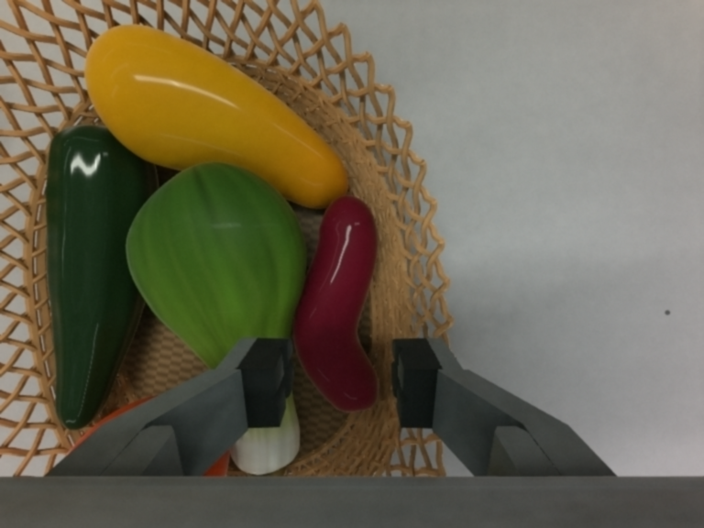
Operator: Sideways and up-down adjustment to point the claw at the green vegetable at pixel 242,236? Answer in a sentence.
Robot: Relative to where the gripper currently aims, the green vegetable at pixel 242,236 lies 43 millimeters to the left and 34 millimeters up.
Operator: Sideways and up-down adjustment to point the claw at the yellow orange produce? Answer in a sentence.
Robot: Relative to where the gripper currently aims, the yellow orange produce lies 62 millimeters to the left and 87 millimeters up.
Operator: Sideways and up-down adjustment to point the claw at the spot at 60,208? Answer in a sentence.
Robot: Relative to where the gripper currently aims, the spot at 60,208 lies 139 millimeters to the left and 45 millimeters up.
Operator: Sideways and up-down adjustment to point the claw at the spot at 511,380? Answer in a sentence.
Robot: Relative to where the gripper currently aims, the spot at 511,380 lies 112 millimeters to the right and 71 millimeters down.
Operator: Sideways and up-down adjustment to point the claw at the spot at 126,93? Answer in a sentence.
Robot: Relative to where the gripper currently aims, the spot at 126,93 lies 93 millimeters to the left and 93 millimeters up.
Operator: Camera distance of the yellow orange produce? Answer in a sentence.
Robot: In camera coordinates, the yellow orange produce has a depth of 115 millimeters.
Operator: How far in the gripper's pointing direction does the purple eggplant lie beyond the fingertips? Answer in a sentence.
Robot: In the gripper's forward direction, the gap from the tips to the purple eggplant measures 47 millimeters.
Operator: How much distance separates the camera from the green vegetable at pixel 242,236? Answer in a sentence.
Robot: In this image, the depth of the green vegetable at pixel 242,236 is roughly 106 millimeters.
